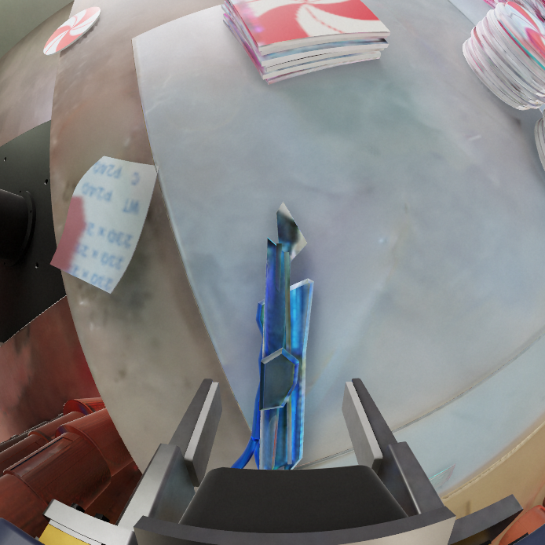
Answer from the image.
> Determine whether the swirl square @ [294, 5] is positioned at a distance of less than 81 millimetres from the camera. Yes or no?
No.
> Are the camera and the blue utility knife @ [272, 315] separated by more than 80 millimetres? Yes or no?
Yes.
> depth from camera for the reddish-brown cylinder @ [68, 480]
Tell me briefly.
Close to 147 millimetres.
> Camera distance of point [201, 398]? Answer in a sentence.
I'd estimate 103 millimetres.
> What is the distance between the swirl square @ [294, 5] and the reddish-brown cylinder @ [68, 480], measured point to point? Tell me briefly.
About 437 millimetres.
> Depth of point [486, 471] from the viewer? Answer in a sentence.
That's 144 millimetres.
> hey which is further back, point [83, 461] or point [82, 374]
Answer in a sentence.
Point [82, 374] sits farther back.
> Please determine how far apart point [473, 304] and the blue utility knife @ [272, 315] are. Tell me briefly.
About 142 millimetres.
